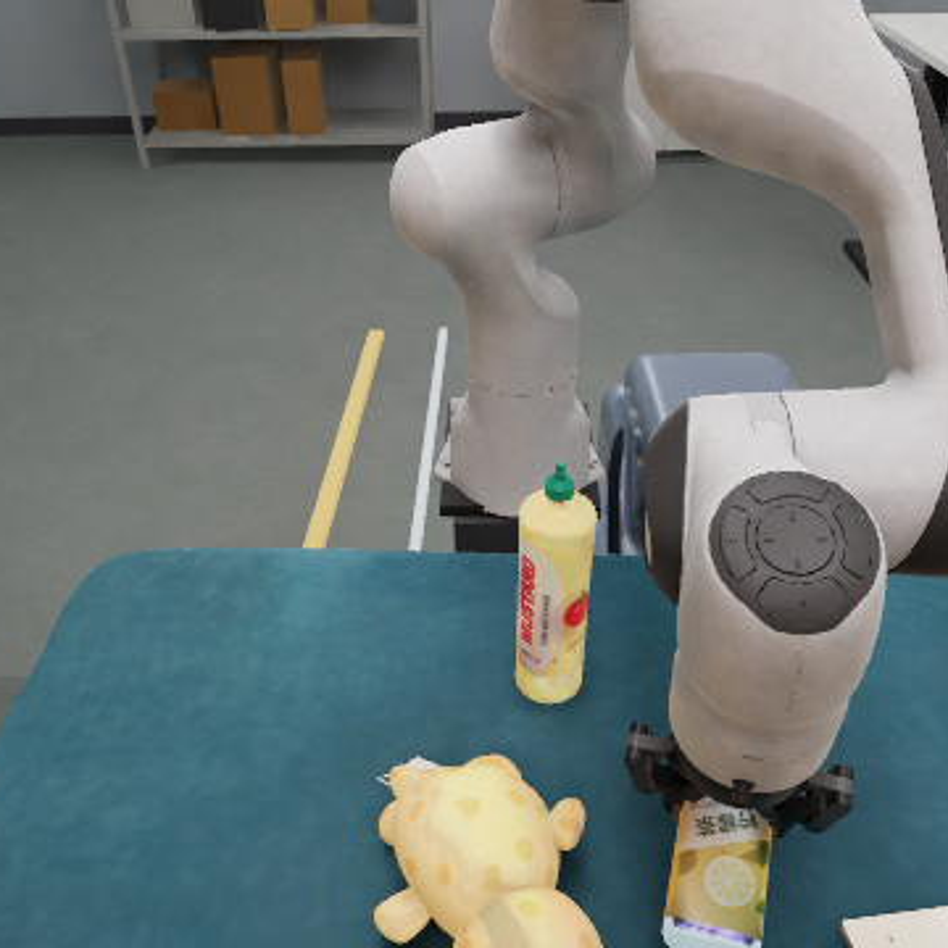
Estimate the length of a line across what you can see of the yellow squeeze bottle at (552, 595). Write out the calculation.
True size ≈ 5.3 cm
Opposite edges: (519, 595), (587, 597)
Size in pixels = √((587 − 519)² + (597 − 595)²) = 68 px
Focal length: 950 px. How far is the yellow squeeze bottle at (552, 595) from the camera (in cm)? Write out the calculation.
Distance from the camera = focal length × true size / size in pixels = 950 × 5.3 / 68 = 74.0 cm
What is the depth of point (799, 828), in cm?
71.6
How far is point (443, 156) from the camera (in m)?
0.78
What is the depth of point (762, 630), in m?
0.39
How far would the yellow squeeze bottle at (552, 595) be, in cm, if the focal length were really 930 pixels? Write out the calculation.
Distance from the camera = focal length × true size / size in pixels = 930 × 5.3 / 68 = 72.5 cm
